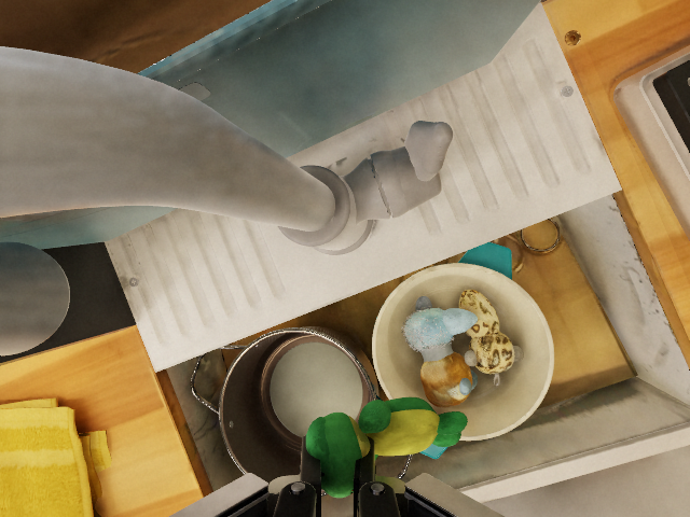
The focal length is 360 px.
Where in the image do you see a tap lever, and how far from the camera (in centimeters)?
(415, 180), 16.9 centimeters

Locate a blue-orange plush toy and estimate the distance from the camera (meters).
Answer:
(438, 365), 0.279 meters

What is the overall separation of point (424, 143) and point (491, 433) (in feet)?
0.698

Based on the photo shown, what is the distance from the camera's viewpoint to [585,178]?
0.703ft

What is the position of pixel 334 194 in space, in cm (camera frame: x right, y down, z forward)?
(-0.5, -2.8, 16.0)

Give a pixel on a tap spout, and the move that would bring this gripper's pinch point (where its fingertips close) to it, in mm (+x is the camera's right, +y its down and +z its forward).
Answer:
[81,117], offset (-27, -104, -120)

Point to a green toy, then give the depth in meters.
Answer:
(376, 419), 0.142 meters

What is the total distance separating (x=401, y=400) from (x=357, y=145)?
15.4cm

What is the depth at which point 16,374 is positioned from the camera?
0.277 m

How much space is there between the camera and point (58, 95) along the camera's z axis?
0.130 feet

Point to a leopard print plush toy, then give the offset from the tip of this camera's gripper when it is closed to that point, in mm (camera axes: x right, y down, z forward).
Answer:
[483, 355], offset (108, -14, 115)

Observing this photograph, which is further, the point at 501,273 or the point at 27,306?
the point at 501,273

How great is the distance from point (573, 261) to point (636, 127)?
0.396 ft

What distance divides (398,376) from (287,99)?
0.246 metres

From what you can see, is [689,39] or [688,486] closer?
[689,39]

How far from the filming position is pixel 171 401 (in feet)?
0.866

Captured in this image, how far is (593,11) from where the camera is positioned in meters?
0.211

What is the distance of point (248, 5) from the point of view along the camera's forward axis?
0.435ft

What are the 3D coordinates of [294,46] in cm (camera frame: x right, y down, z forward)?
(-1.3, -5.4, 9.2)

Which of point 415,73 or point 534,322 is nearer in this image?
point 415,73

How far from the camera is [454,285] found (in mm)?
313

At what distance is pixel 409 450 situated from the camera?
0.537 feet
